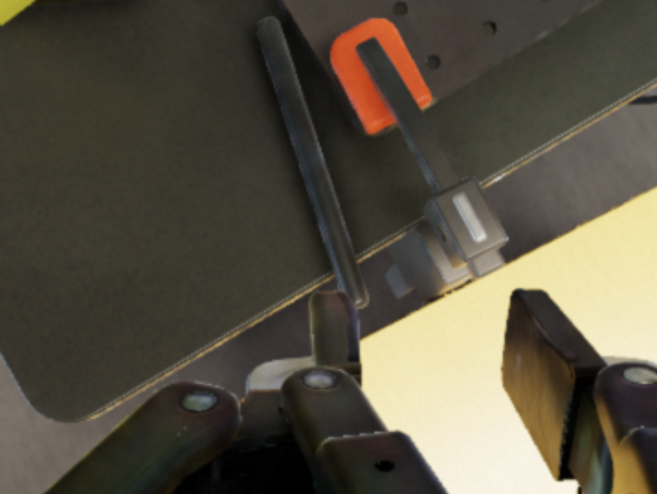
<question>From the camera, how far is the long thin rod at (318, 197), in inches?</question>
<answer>About 13.0 inches.</answer>
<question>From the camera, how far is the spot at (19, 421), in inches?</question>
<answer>About 51.8 inches.</answer>
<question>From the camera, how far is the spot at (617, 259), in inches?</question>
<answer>About 14.9 inches.</answer>
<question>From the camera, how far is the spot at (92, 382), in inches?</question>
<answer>About 12.9 inches.</answer>
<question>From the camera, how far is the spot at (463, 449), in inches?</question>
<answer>About 14.4 inches.</answer>
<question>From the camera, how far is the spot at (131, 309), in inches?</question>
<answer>About 13.1 inches.</answer>
